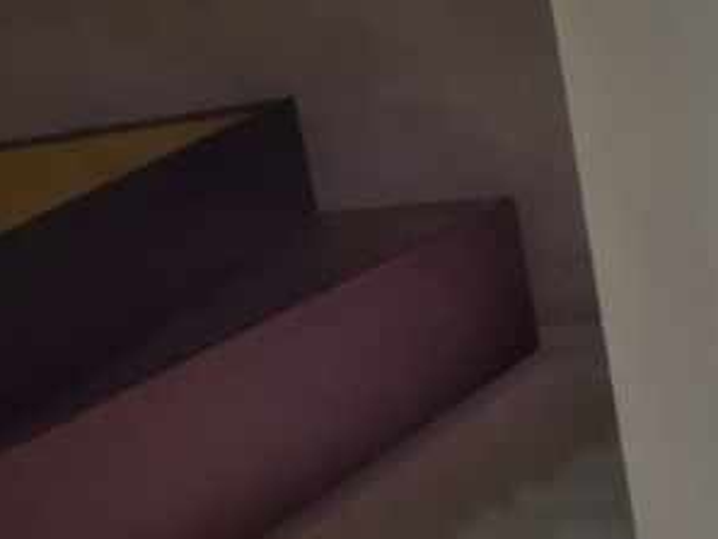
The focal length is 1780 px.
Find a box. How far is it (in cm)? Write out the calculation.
Position in the image: (180, 392)
Endpoints: (128, 338), (262, 536)
Apparent size = sqrt((262 - 128)**2 + (536 - 338)**2) = 239 px
Physical size ~ 6.2 cm
Distance = focal length * physical size / apparent size = 1780 * 6.2 / 239 = 46.2 cm
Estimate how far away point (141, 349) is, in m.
0.455
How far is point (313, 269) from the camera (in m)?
0.519
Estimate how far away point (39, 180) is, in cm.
63.8
